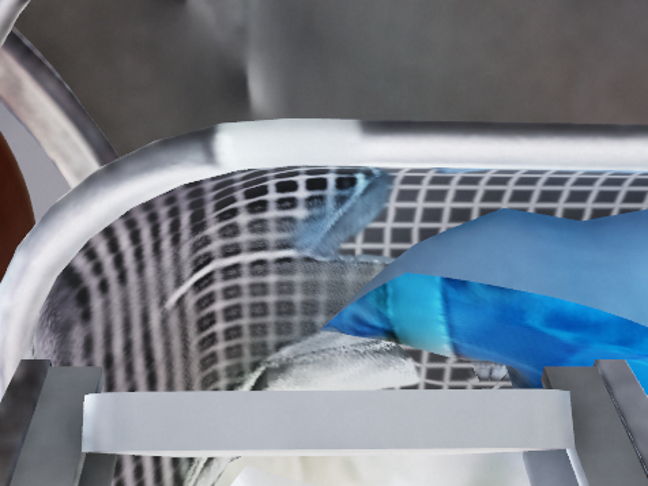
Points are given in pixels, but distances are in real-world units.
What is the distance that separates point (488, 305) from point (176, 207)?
0.063 metres

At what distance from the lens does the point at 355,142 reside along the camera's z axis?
120mm

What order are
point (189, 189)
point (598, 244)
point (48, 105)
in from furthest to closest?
point (48, 105), point (598, 244), point (189, 189)

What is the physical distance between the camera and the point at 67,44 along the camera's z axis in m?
0.328

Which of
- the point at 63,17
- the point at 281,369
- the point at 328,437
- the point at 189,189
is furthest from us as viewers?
the point at 63,17

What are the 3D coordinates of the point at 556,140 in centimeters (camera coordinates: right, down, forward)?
(3.4, -1.5, 12.2)

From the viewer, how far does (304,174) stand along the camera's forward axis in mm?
177

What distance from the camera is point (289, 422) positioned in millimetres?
100

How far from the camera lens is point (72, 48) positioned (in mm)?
329

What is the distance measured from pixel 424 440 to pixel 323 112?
261mm

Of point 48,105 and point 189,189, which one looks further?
point 48,105

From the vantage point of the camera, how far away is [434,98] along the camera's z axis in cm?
34.8

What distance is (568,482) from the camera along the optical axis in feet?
0.388

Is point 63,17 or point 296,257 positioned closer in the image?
point 296,257

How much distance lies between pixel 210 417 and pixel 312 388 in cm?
12.2

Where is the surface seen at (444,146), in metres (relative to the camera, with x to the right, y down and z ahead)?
(0.017, -0.014, 0.121)

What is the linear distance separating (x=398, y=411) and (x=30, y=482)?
4.6 cm

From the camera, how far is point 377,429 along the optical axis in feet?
0.329

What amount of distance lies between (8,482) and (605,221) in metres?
0.141

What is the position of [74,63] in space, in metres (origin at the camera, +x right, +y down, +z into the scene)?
(-0.102, -0.074, 0.332)

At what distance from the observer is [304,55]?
335mm

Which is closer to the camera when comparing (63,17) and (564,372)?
(564,372)

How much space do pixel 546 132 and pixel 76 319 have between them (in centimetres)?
9.6
